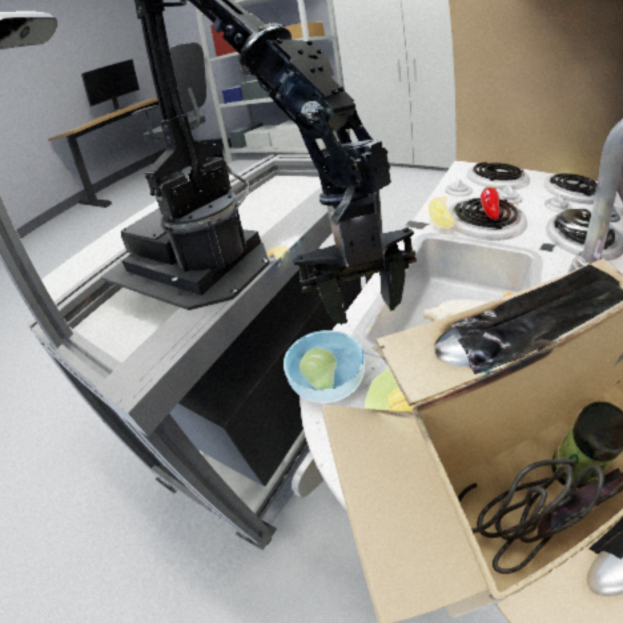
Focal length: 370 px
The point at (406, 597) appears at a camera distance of 9.8 centimeters.
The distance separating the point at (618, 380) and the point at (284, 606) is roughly 72.4 centimeters.
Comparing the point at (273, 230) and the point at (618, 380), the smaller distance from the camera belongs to the point at (618, 380).
